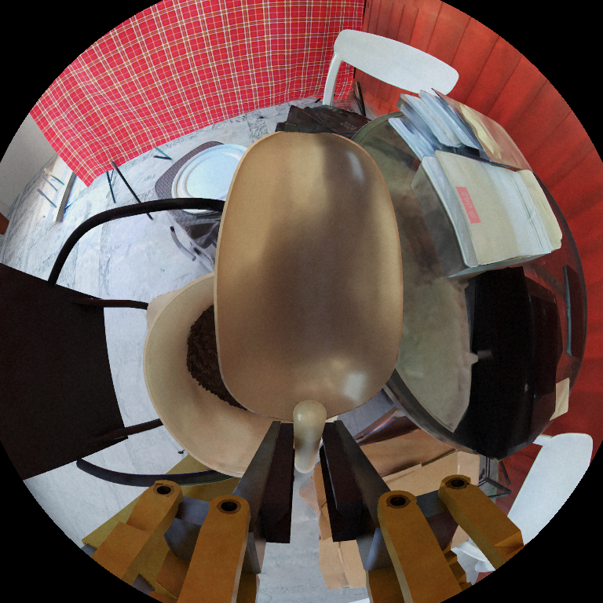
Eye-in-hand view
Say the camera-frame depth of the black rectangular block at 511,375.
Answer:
14.4cm
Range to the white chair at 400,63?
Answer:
36.8cm
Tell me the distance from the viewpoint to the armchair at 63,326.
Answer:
29.8cm
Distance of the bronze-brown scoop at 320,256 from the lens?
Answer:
8.6cm
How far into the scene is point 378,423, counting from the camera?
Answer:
41.2cm
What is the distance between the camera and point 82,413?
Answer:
27.9cm
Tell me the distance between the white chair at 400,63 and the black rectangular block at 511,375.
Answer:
81.8cm
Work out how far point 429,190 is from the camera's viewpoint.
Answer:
19.9cm
